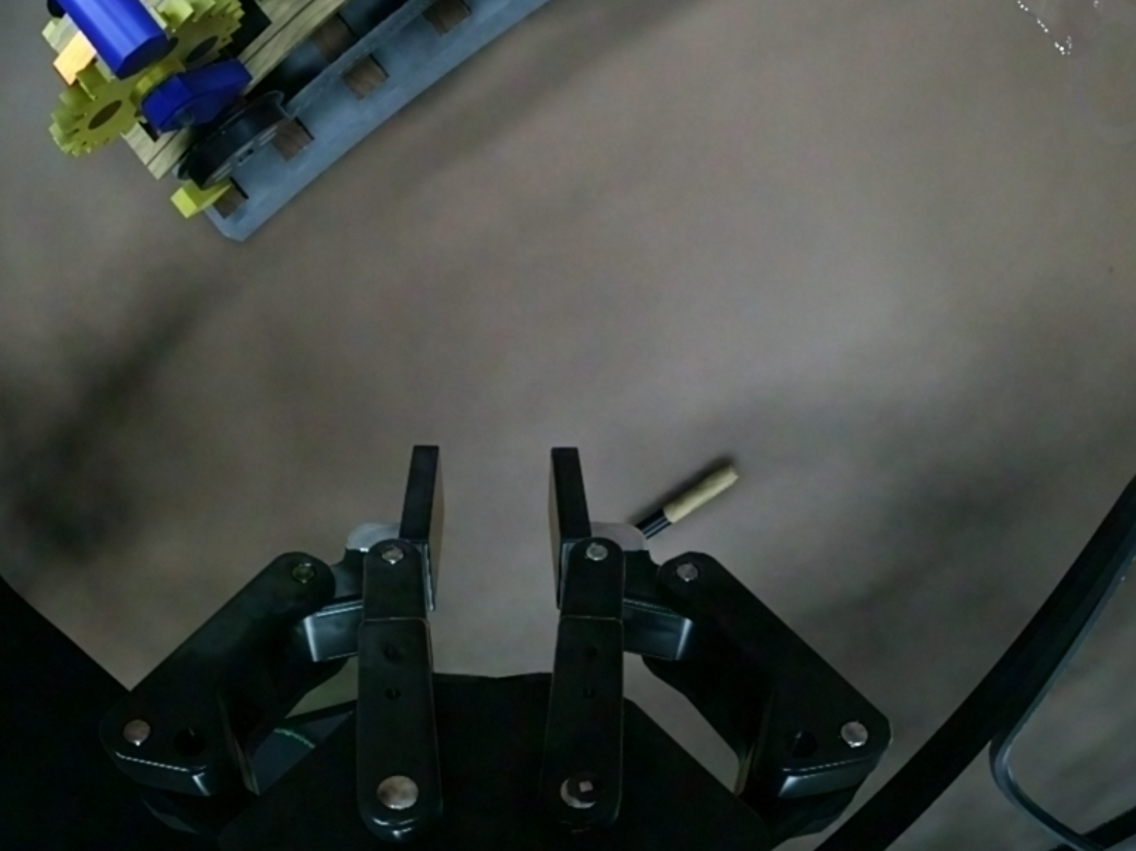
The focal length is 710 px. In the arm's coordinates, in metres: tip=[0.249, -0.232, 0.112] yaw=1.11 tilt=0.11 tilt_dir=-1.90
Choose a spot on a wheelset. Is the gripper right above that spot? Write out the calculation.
Wheelset: at (211, 154)
Where the gripper would land: (535, 276)
Gap right in the picture ~ -0.116 m
Gap up in the picture ~ 0.073 m
Picture right, in the arm's axes = (cos(yaw), sin(yaw)) = (cos(1.11), sin(1.11)) = (0.445, 0.896)
Picture up, in the arm's axes = (-sin(yaw), cos(yaw)) = (-0.896, 0.445)
Move = gap right * picture right + gap up * picture up = -0.116 * (0.445, 0.896) + 0.073 * (-0.896, 0.445) = (-0.117, -0.071) m
Target = tip + move = (0.249, -0.232) + (-0.117, -0.071) = (0.132, -0.303) m
Distance to move = sqrt((-0.117)**2 + (-0.071)**2) = 0.137 m
Lined up (within 0.02 m)? 0.137 >= 0.02, so no
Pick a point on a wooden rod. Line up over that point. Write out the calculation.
Wooden rod: at (691, 501)
Where the gripper would land: (535, 276)
Gap right in the picture ~ 0.086 m
Gap up in the picture ~ -0.116 m
Picture right, in the arm's axes = (cos(yaw), sin(yaw)) = (cos(1.11), sin(1.11)) = (0.445, 0.896)
Picture up, in the arm's axes = (-sin(yaw), cos(yaw)) = (-0.896, 0.445)
Move = gap right * picture right + gap up * picture up = 0.086 * (0.445, 0.896) + (-0.116) * (-0.896, 0.445) = (0.142, 0.025) m
Target = tip + move = (0.249, -0.232) + (0.142, 0.025) = (0.391, -0.207) m
Distance to move = sqrt(0.142**2 + 0.025**2) = 0.144 m
Lined up to begin with (within 0.02 m)? 0.144 >= 0.02, so no
